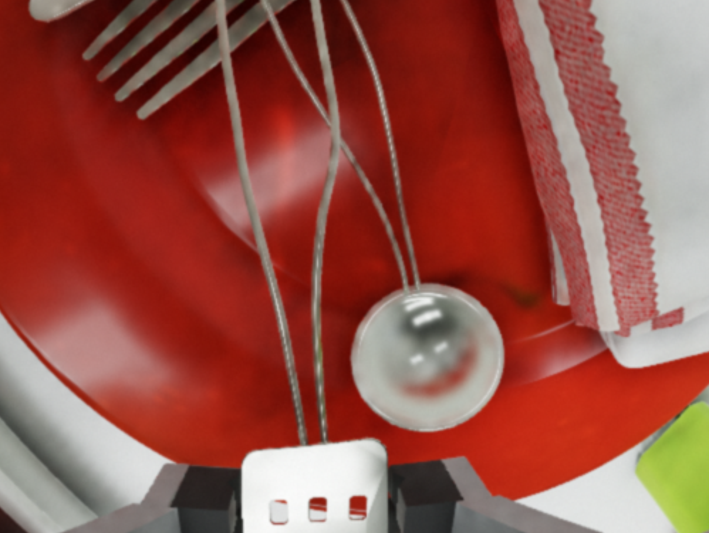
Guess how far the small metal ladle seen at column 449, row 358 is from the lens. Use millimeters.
It's 114 mm away.
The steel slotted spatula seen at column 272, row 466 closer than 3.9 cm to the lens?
No
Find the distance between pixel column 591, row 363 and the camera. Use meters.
0.12 m from the camera.
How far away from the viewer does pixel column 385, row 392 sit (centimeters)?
Approximately 11 cm.
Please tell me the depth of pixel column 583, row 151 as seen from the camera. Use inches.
Roughly 3 in.
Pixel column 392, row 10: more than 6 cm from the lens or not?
Yes
